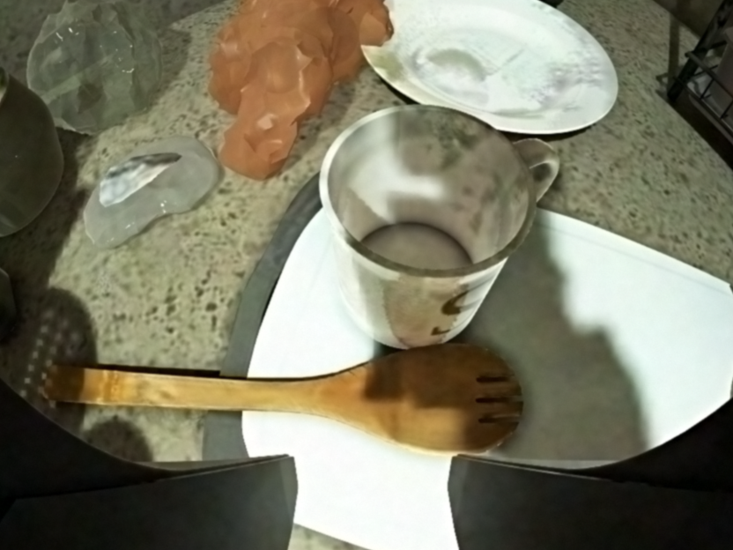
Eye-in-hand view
**Is the white plate @ column 517, row 79 further left than the gripper is? Write 1 for yes and 0 for no.**
0

**Is the white mug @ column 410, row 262 further left than the gripper is? Write 1 for yes and 0 for no.**
0

**Is the shiny white scrap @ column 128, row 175 further left than the gripper is? Write 1 for yes and 0 for no.**
1

**Is the surface at column 335, row 165 further left than the gripper is? Write 1 for yes and 0 for no.**
1

**Is the wooden slotted spoon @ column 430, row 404 further left than the gripper is? Write 1 for yes and 0 for no.**
0

**Is the surface at column 492, row 327 further left than the gripper is? Write 1 for yes and 0 for no.**
0

**What is the separation between the fingertips and the surface at column 611, row 296? Tell me briefly.**
It measures 9.3 in.

**Point the gripper at the shiny white scrap: going by the camera picture, up or down? Tell me briefly.**
Up, toward the shiny white scrap.

